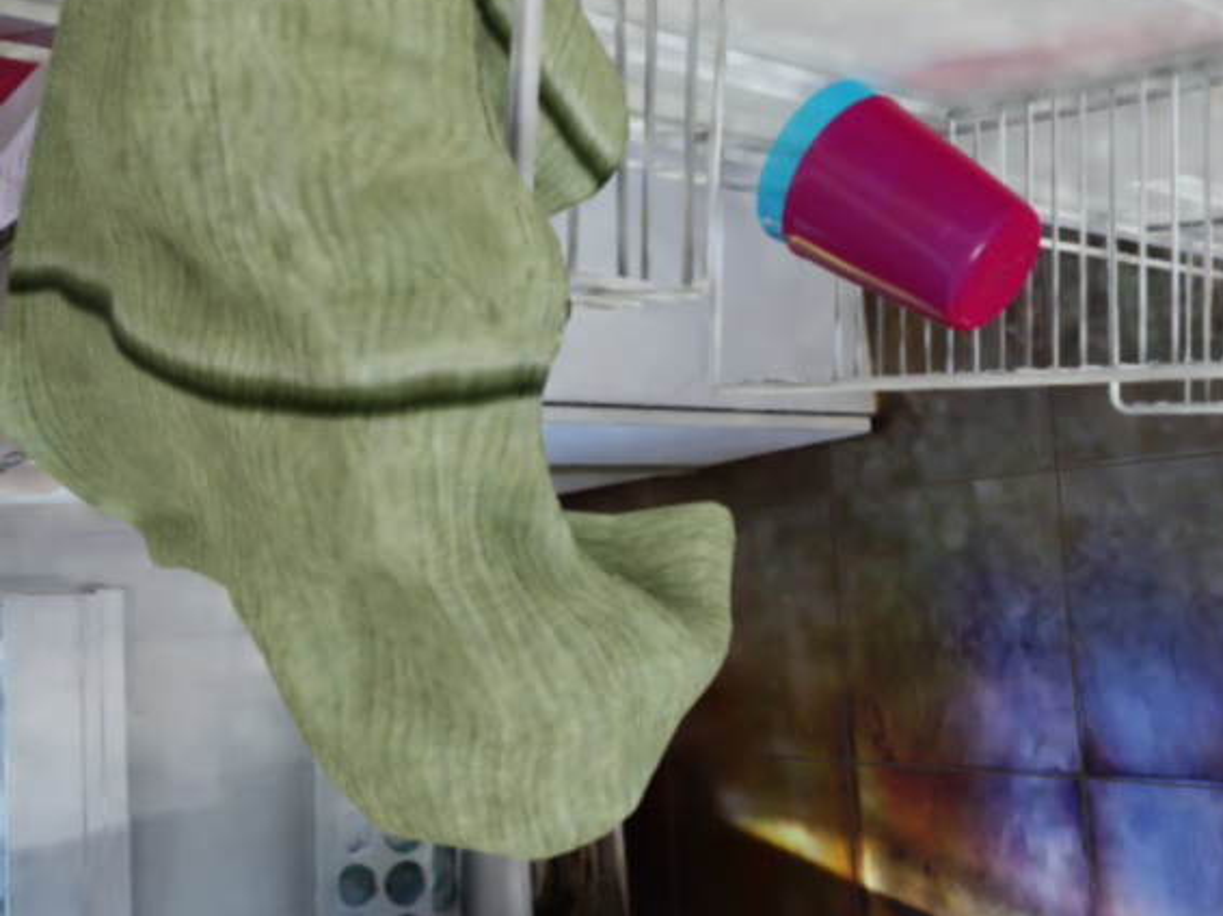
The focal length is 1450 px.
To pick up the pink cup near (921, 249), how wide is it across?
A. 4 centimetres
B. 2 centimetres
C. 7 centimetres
C. 7 centimetres
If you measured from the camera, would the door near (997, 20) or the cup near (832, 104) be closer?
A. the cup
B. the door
B. the door
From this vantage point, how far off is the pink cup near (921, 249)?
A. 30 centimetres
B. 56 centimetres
B. 56 centimetres
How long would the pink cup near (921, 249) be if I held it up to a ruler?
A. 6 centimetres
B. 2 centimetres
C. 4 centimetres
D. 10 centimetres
D. 10 centimetres
